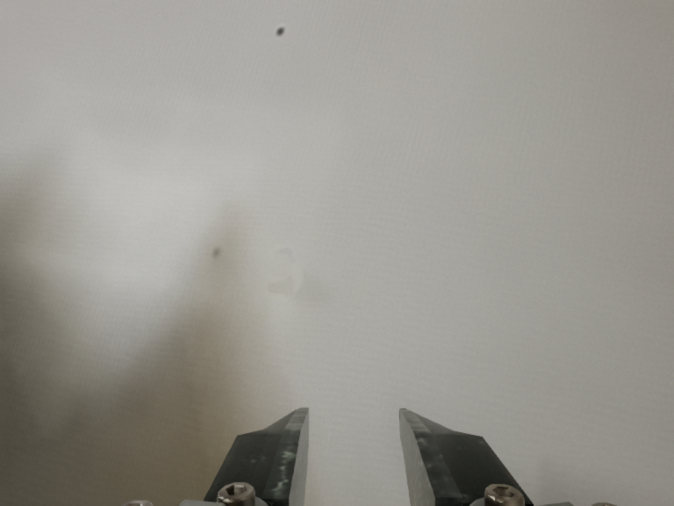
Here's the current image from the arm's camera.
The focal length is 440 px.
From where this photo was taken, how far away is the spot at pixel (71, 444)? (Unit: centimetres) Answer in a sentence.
Seen from the camera, the spot at pixel (71, 444) lies at a depth of 20 centimeters.

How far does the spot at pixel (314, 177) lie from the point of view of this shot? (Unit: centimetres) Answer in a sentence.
The scene depth at the spot at pixel (314, 177) is 24 centimeters.

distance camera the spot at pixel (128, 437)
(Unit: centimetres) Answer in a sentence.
In this image, the depth of the spot at pixel (128, 437) is roughly 20 centimeters.

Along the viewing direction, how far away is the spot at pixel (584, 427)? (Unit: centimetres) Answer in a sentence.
Looking through the camera, the spot at pixel (584, 427) is about 18 centimeters away.

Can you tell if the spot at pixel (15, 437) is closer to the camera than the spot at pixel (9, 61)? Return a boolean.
true

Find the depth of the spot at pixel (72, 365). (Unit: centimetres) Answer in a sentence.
In this image, the depth of the spot at pixel (72, 365) is roughly 22 centimeters.

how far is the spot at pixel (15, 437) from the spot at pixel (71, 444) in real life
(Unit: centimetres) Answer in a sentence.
The estimated distance from the spot at pixel (15, 437) to the spot at pixel (71, 444) is 3 centimeters.

